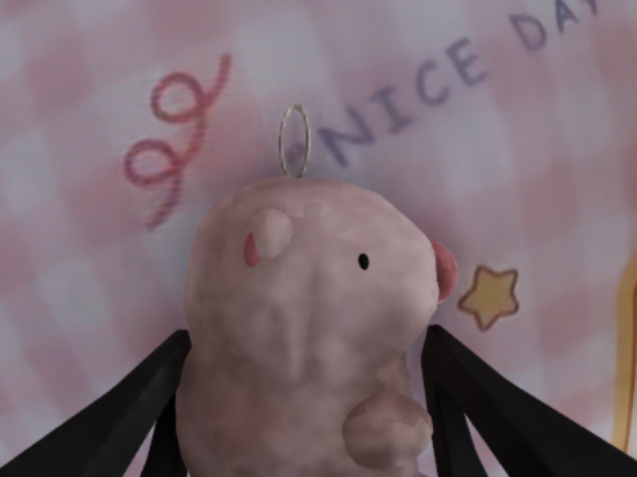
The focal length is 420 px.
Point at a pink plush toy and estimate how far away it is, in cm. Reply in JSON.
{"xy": [336, 394], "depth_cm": 8.3}
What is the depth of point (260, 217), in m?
0.076
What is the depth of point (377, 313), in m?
0.080
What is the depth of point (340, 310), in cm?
7.7
